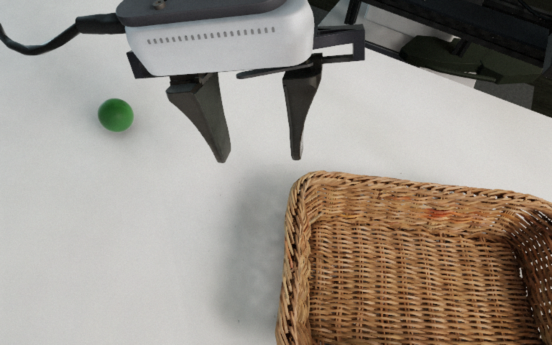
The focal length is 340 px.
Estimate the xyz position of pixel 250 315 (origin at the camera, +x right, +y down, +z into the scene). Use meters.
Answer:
(-0.026, 0.146, 0.350)

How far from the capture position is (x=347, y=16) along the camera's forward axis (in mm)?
1086

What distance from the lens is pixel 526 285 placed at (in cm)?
37.4

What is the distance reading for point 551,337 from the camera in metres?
0.334

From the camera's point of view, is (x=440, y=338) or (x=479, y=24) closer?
(x=440, y=338)

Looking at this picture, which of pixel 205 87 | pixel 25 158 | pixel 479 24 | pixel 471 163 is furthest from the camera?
pixel 479 24

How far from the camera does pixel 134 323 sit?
0.338 meters

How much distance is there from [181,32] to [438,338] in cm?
35.5

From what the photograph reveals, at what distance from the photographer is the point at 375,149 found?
1.572 feet

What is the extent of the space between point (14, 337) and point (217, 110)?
29.3cm

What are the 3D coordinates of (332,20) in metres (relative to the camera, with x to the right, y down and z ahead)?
(0.183, -0.494, 1.113)

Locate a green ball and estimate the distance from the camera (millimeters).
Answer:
(118, 111), 433 millimeters

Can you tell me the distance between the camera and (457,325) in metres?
0.342

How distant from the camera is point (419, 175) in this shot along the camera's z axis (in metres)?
0.460

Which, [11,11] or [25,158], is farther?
[11,11]

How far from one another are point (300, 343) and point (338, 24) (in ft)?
3.431

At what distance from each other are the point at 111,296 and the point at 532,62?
0.714 metres

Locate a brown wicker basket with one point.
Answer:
(295, 307)

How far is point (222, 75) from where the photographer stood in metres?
0.539
